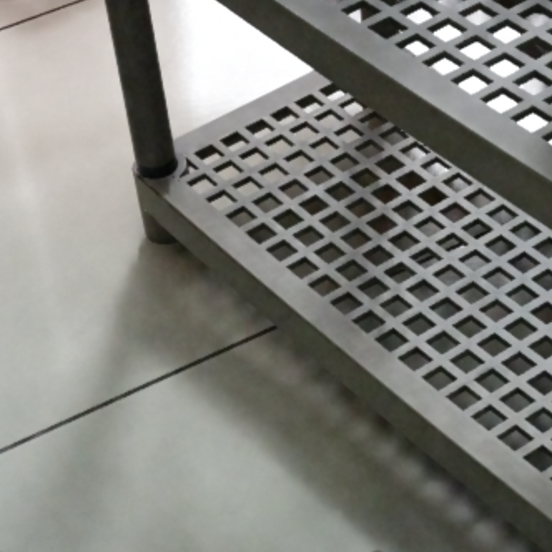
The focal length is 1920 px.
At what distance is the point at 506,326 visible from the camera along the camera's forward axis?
1.026m

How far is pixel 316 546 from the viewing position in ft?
3.192

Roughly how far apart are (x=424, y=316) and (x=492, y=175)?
0.768ft

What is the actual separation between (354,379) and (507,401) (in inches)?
3.38

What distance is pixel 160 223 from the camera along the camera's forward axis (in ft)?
3.781

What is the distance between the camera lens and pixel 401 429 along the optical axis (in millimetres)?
1005

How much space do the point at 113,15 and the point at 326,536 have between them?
0.317 metres

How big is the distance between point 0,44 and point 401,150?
361 millimetres

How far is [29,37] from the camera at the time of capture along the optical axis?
137.7 centimetres

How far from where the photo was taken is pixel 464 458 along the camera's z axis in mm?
960

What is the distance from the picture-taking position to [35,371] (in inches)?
43.32

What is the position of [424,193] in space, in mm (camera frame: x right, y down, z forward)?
(87, -48, 1121)

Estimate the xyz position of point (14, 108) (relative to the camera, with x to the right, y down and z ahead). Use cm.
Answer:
(-17.6, -11.3, 130.8)

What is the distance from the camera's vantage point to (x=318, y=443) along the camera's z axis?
3.379 feet

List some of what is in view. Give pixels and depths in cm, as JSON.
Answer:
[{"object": "leg", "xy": [135, 34], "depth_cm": 108.4}]
